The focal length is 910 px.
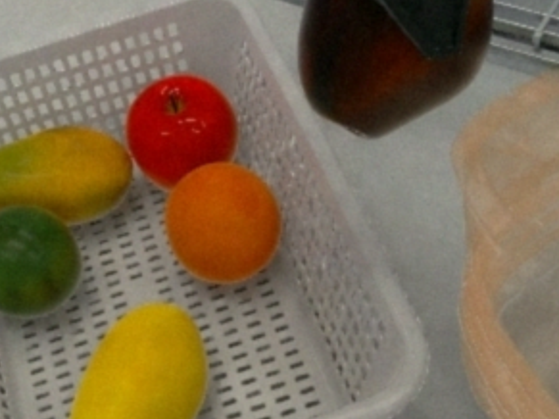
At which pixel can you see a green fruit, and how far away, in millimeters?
(41, 246), 563 millimeters

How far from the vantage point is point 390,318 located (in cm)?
46.9

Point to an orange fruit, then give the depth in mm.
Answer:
(214, 223), 559 mm

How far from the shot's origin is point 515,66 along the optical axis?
0.744 meters

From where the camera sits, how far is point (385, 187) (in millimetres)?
659

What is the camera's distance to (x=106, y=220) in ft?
2.147

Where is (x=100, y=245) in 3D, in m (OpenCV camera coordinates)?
(-0.127, 0.025, 0.641)

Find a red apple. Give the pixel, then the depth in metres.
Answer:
(173,137), 0.607 metres

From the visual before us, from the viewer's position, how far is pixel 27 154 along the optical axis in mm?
610

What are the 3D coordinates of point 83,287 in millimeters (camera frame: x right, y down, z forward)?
(-135, 53, 619)

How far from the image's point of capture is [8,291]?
0.560m

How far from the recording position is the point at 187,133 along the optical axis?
608 mm

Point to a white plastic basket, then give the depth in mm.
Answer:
[206, 29], 653 mm

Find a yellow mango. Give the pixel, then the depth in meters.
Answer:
(158, 396), 0.498 meters

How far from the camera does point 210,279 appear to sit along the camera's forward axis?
23.01 inches
